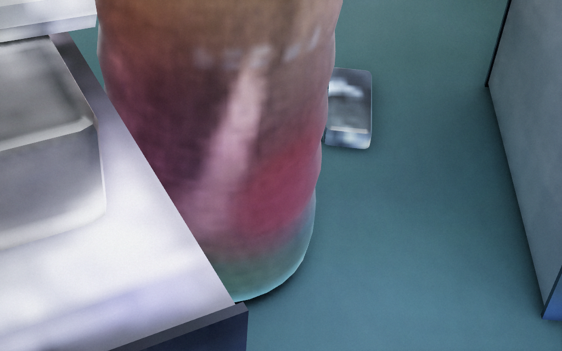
Query: does the spot at pixel 68,51 sit further than 3.4in away from the lens
Write 1 for yes and 0 for no.
Result: 1
Query: So how far is the spot at pixel 537,45 from the spot at pixel 287,62? Measure in inches. No need to be exact. Leave out the unit.
Result: 5
Query: Range to the spot at pixel 537,45? Measure in inches. No need to be exact. Leave out the unit.
Result: 12
Query: From the camera, how far is the spot at pixel 526,30? Measure in inches. No need to be exact. Leave out the unit.
Result: 12
Query: Find the distance between the spot at pixel 287,62 and the camera. Measure in inches. No need to be exact. Leave out the unit.
Result: 8
Query: What's the camera's distance to the spot at pixel 179,153? Measure in inches. No need to be exact. Leave out the unit.
Result: 8
